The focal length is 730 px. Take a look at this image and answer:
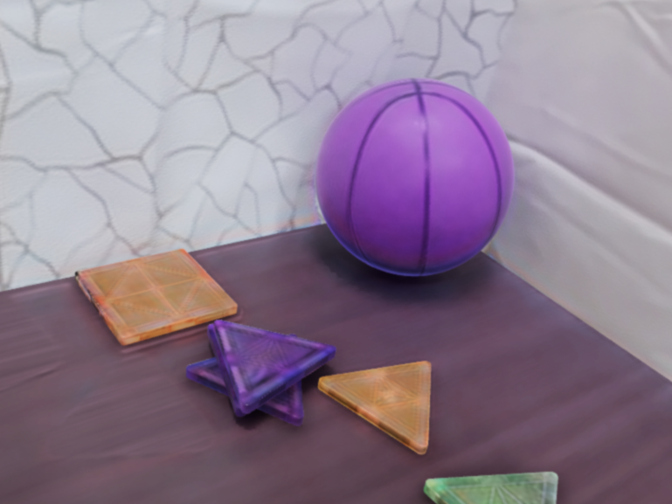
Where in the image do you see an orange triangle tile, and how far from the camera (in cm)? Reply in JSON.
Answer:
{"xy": [404, 403], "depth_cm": 39.5}

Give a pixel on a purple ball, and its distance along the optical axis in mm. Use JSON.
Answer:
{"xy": [435, 190], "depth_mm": 437}

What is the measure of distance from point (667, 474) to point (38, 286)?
1.241 ft

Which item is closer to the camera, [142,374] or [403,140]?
[142,374]

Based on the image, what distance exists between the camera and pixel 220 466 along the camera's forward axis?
34.7 centimetres

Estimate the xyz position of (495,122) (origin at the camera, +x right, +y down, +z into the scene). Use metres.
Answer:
(0.104, -0.084, 0.470)

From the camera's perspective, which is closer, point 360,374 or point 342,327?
point 360,374

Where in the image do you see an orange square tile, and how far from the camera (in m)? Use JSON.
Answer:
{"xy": [161, 289], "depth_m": 0.452}

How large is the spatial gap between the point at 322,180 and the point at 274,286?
0.253 feet

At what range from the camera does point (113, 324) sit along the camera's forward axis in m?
0.416

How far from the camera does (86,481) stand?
0.328 metres

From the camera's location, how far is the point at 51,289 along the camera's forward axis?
447mm

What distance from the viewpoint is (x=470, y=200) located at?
17.49 inches

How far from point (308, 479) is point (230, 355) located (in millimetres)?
80

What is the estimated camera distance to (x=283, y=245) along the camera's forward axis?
1.752 ft

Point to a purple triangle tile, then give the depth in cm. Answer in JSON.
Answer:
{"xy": [264, 355], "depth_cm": 39.3}

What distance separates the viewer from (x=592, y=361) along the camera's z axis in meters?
0.465

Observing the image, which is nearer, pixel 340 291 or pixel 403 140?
pixel 403 140

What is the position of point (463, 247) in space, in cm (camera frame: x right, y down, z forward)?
(8.2, -0.3, 46.4)

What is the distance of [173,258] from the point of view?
484 millimetres

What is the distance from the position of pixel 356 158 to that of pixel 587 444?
0.212 meters
